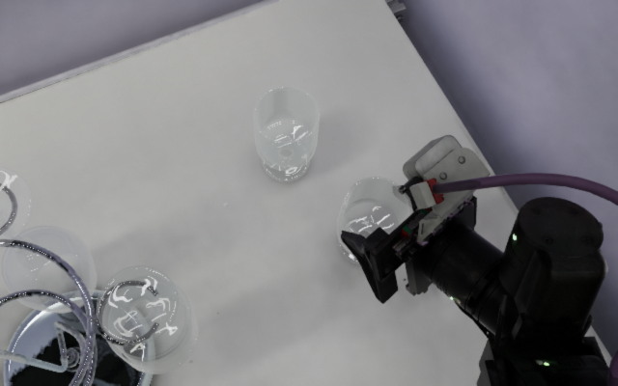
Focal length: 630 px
the clear wine glass at 288,156 depth value (cm)	65.4
the point at 287,68 camera distance (cm)	79.2
depth at the point at 352,264 (cm)	70.1
the clear wine glass at 288,156 distance from the point at 91,202 (cm)	24.1
the point at 114,18 depth value (cm)	74.1
the point at 409,179 vs the point at 91,202 nearer	point at 409,179
the point at 484,131 camera range (cm)	81.0
